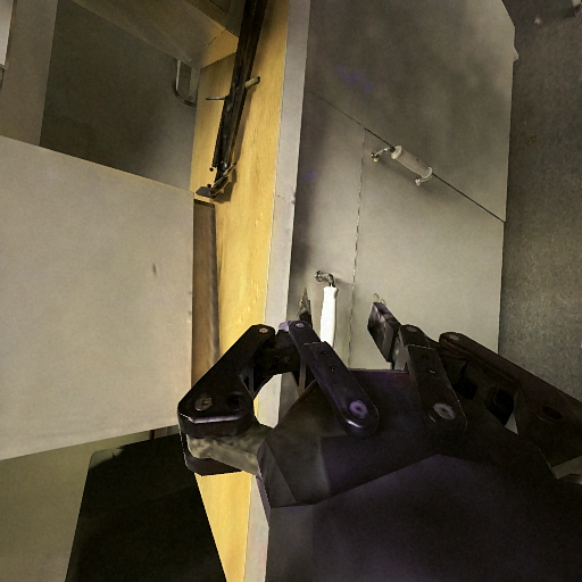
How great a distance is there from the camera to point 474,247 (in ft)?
1.958

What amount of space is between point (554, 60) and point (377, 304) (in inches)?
46.43

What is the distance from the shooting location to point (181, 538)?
619mm

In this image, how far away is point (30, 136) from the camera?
791 millimetres

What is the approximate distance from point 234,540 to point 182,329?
0.256 meters

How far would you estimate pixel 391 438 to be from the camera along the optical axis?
0.225 feet

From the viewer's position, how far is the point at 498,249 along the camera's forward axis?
0.686 meters

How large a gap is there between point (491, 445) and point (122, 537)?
2.986 feet

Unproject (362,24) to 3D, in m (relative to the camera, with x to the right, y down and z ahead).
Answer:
(0.109, -0.409, 0.363)

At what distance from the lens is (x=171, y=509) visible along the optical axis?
0.666 metres

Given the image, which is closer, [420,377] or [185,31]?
[420,377]

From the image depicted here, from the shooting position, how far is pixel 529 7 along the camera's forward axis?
30.91 inches

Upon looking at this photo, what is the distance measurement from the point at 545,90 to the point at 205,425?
4.084 ft

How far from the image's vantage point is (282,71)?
0.878 ft

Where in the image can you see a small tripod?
[222,180]

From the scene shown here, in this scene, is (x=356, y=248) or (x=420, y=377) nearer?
(x=420, y=377)

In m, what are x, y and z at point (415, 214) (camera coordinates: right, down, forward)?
(0.237, -0.146, 0.450)

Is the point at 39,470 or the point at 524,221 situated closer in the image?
the point at 524,221
